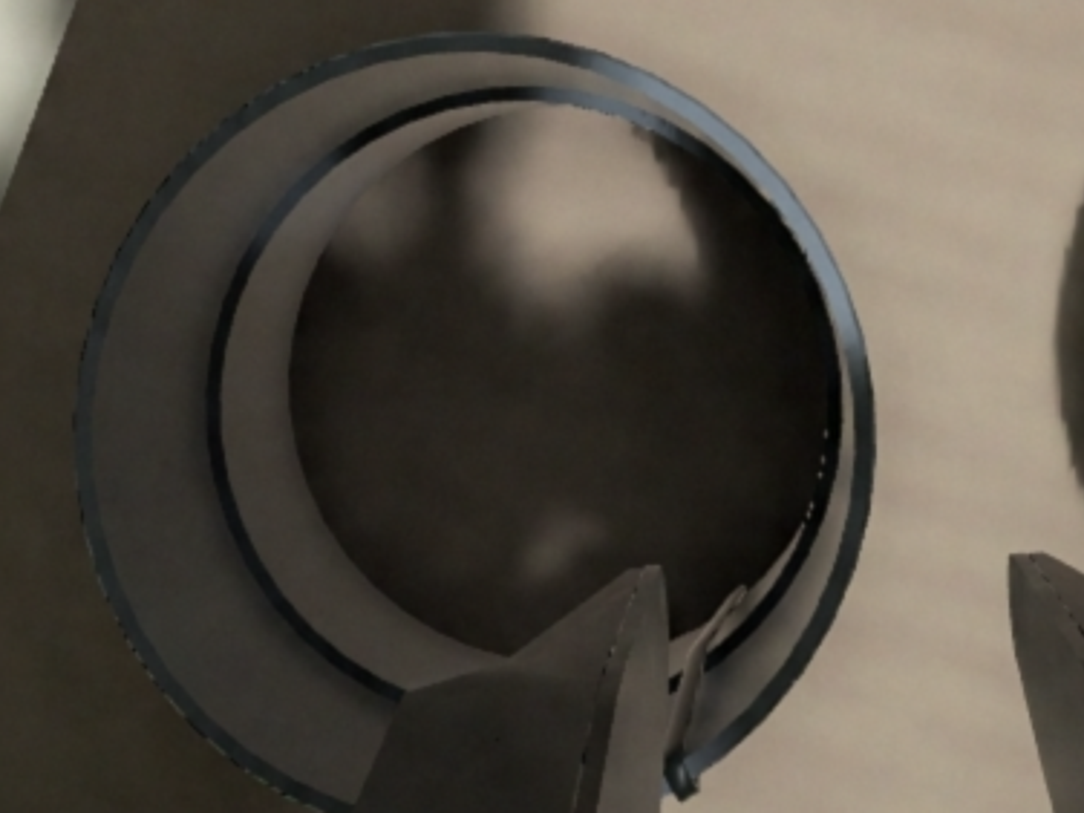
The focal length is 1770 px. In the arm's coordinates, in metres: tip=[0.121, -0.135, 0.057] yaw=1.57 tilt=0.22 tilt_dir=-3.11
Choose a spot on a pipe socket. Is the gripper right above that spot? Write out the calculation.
Pipe socket: at (318, 710)
Going straight down, the gripper lands at: (826, 493)
Gap right in the picture ≈ -0.053 m
Gap up in the picture ≈ -0.017 m
Picture right, in the arm's axes = (cos(yaw), sin(yaw)) = (cos(1.57), sin(1.57)) = (0.001, 1.000)
Picture up, in the arm's axes = (-sin(yaw), cos(yaw)) = (-1.000, 0.001)
Move = gap right × picture right + gap up × picture up = -0.053 × (0.001, 1.000) + (-0.017) × (-1.000, 0.001) = (0.017, -0.053) m
Target = tip + move = (0.121, -0.135) + (0.017, -0.053) = (0.138, -0.188) m
Distance to move = √(0.017² + (-0.053)²) = 0.056 m
Lined up (within 0.02 m)? 0.056 ≥ 0.02, so no
